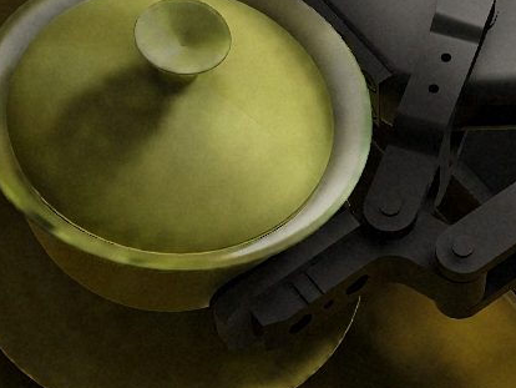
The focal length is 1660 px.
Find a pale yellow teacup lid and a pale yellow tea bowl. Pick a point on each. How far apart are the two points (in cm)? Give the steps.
Pale yellow teacup lid: at (87, 106), depth ≈ 36.0 cm
Pale yellow tea bowl: at (143, 275), depth ≈ 36.0 cm
Difference in the image plane ≈ 3.9 cm
Depth difference = 36.0 - 36.0 = 0.0 cm
Total distance = √(difference in the image plane² + depth difference²) = √(3.9² + 0.0²) = 3.9 cm
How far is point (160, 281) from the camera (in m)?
0.36
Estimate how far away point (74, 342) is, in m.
0.39
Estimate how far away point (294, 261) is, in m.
0.37
